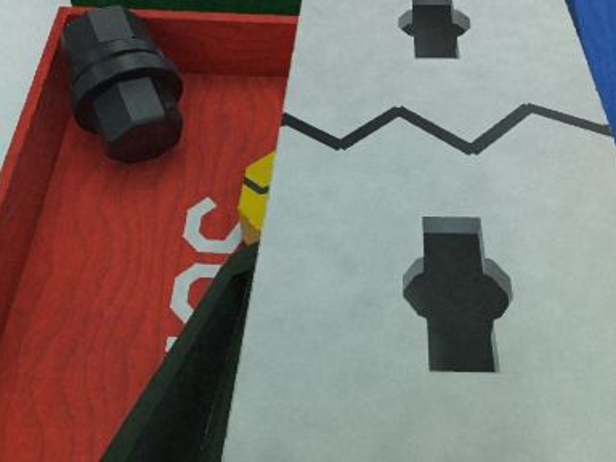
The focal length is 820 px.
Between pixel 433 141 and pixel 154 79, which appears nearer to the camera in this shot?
pixel 433 141

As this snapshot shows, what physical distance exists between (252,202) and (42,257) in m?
0.073

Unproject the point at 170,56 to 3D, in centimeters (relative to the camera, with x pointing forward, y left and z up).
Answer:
(30.3, 5.1, 6.4)

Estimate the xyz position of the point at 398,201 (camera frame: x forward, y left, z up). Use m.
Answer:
(0.115, -0.013, 0.004)

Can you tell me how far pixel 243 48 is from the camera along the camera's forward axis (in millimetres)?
297

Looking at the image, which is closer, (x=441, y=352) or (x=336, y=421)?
(x=336, y=421)

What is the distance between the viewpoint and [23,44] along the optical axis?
12.92 inches

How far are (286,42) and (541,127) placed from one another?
7.06 inches

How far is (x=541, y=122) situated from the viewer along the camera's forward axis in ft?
0.420

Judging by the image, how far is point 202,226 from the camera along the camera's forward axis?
0.270 metres

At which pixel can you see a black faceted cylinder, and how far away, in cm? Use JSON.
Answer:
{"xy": [127, 82], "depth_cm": 26.5}

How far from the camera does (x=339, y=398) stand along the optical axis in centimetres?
9.0

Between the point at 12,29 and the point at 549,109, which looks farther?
the point at 12,29

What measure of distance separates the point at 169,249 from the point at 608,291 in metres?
0.184

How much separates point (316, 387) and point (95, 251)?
0.616 feet

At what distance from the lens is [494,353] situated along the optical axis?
0.096m

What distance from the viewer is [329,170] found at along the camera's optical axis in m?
0.121

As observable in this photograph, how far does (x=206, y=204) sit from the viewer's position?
275mm
